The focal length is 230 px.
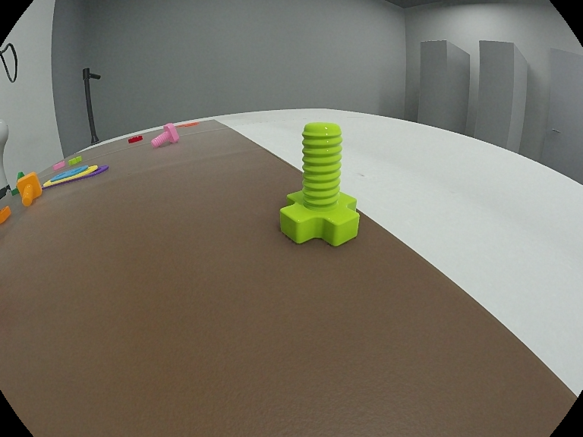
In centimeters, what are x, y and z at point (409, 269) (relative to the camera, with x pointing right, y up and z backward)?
(5.5, -2.4, -9.7)

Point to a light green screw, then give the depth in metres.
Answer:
[331,207], 0.119 metres

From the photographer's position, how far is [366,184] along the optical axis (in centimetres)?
19.4

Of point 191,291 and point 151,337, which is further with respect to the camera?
point 191,291

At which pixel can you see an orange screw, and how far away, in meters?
(32, 186), 0.214 meters

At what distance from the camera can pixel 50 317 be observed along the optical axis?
6.2 cm

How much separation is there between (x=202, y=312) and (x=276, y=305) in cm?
2.9

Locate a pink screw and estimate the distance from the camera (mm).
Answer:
[172,136], 431 mm

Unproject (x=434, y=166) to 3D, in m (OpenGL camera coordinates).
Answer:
(0.183, 0.066, -0.254)

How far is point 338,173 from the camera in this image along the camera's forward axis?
112 mm

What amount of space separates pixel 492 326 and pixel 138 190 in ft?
0.934

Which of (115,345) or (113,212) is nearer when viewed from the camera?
(115,345)

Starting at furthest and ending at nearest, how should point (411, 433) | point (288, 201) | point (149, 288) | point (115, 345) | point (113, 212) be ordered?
point (113, 212)
point (288, 201)
point (149, 288)
point (115, 345)
point (411, 433)

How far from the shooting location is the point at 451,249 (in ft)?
0.359

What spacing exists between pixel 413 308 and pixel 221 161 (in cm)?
25.4

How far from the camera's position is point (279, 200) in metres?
0.164

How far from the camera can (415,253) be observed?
0.350ft

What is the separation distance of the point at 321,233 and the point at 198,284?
6.5 centimetres

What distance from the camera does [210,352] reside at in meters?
0.065

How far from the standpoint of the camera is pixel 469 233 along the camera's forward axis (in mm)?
122
